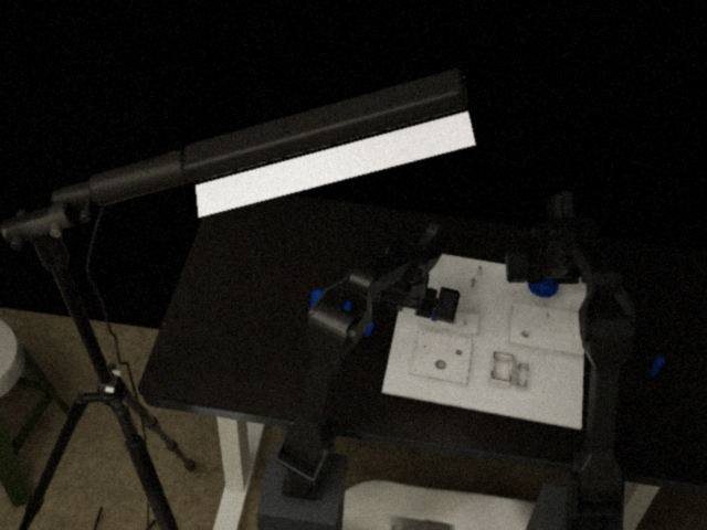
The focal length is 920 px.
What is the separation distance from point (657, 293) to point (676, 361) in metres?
0.180

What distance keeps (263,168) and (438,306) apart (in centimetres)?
67.5

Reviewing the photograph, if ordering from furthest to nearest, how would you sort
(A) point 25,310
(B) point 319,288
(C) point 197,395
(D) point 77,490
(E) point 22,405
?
(A) point 25,310 → (E) point 22,405 → (D) point 77,490 → (B) point 319,288 → (C) point 197,395

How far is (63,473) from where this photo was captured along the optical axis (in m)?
2.594

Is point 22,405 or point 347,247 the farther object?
point 22,405

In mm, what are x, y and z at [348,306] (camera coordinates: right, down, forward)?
(-10, 86, 1903)

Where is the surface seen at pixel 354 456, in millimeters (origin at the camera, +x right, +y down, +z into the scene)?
(2, 555, 2666)

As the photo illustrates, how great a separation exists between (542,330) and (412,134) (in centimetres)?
87.5

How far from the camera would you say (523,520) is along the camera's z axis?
2233 mm

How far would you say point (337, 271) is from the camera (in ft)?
6.515

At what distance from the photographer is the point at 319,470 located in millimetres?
1552

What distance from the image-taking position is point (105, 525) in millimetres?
2497

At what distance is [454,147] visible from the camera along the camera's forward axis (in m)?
1.098

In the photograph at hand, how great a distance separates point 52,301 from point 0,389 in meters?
0.728

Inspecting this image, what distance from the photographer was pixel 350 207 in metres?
2.117

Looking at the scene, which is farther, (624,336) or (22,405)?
(22,405)

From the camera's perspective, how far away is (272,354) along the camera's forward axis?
1.832m
